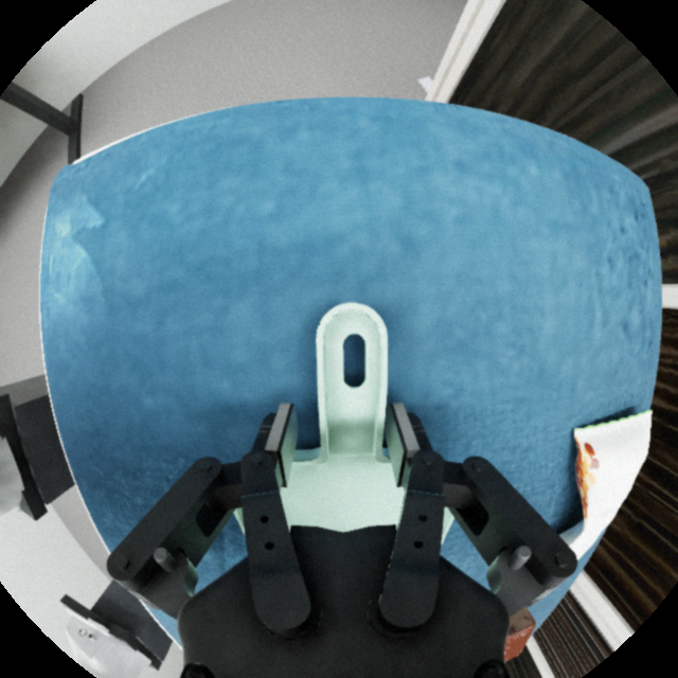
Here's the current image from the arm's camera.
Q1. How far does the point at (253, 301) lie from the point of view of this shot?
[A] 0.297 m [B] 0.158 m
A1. B

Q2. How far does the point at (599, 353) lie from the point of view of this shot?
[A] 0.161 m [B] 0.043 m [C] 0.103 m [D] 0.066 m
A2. A

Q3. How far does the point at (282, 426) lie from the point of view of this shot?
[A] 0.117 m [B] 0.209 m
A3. A

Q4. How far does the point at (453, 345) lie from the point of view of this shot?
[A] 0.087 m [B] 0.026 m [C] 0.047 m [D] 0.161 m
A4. D

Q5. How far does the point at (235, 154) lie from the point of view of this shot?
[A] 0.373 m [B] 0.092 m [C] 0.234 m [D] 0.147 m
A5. D

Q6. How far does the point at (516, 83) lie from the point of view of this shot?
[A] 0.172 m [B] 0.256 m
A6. B

